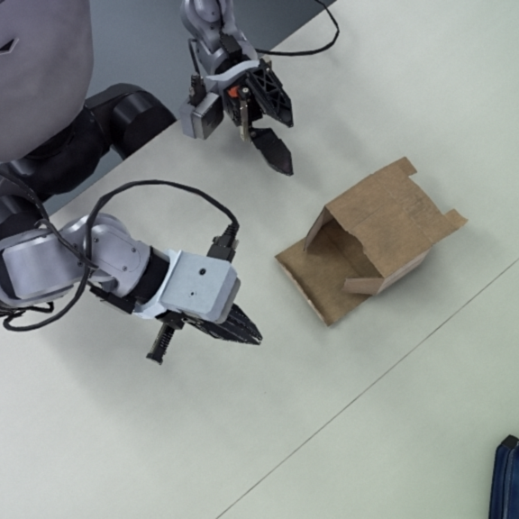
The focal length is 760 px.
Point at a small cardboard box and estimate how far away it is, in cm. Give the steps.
Position in the image: (333, 256)
Opposite edges: (299, 290), (425, 193)
Size in the image = √((425 - 299)² + (290 - 193)²) = 159 px
True size ≈ 17.2 cm
Distance from the camera = focal length × true size / size in the image = 760 × 17.2 / 159 = 82.2 cm
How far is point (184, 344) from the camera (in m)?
0.85
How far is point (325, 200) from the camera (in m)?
0.90
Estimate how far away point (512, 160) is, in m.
0.89
